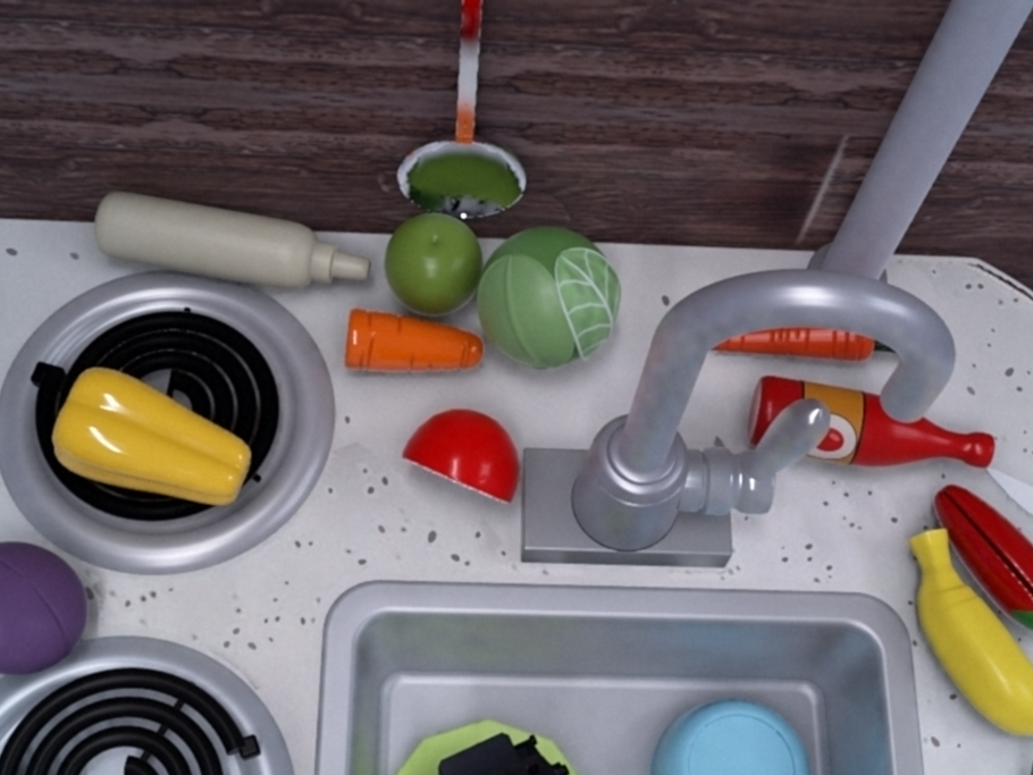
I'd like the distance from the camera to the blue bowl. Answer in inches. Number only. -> 26.9
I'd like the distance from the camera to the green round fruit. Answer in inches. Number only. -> 27.0
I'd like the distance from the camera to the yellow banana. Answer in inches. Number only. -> 25.2
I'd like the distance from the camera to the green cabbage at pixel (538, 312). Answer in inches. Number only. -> 26.0
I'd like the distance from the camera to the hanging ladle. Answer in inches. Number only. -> 27.3
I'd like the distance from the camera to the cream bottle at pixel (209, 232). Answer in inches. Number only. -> 27.4
